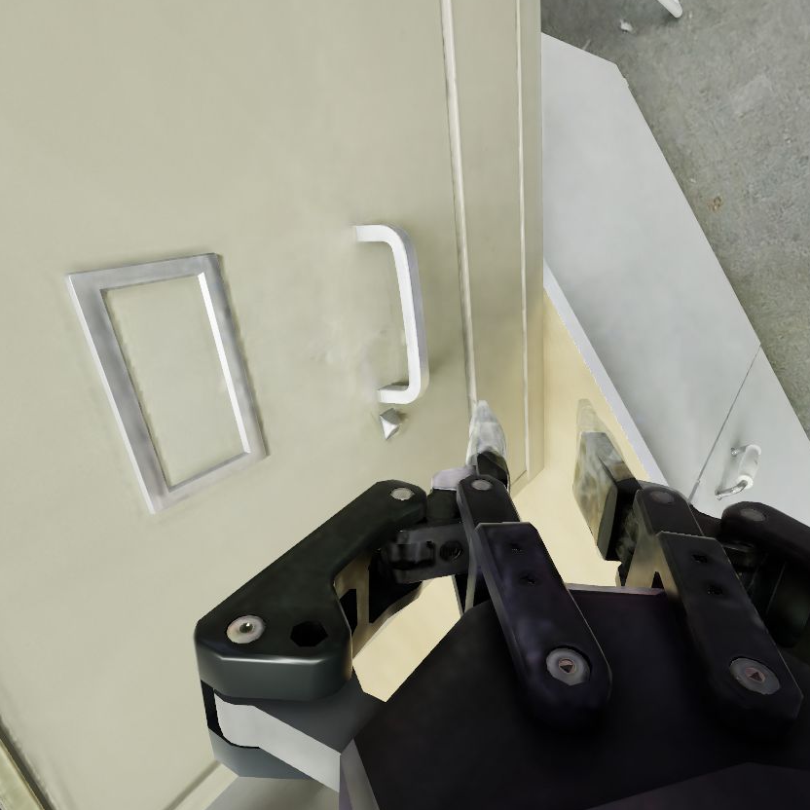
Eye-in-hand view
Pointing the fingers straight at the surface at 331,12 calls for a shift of 7.8 cm left and 14.2 cm up.
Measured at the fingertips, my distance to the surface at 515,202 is 27.5 cm.
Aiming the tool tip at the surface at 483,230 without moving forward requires 0.1 cm left and 4.8 cm up.
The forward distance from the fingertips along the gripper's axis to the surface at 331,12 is 12.4 cm.
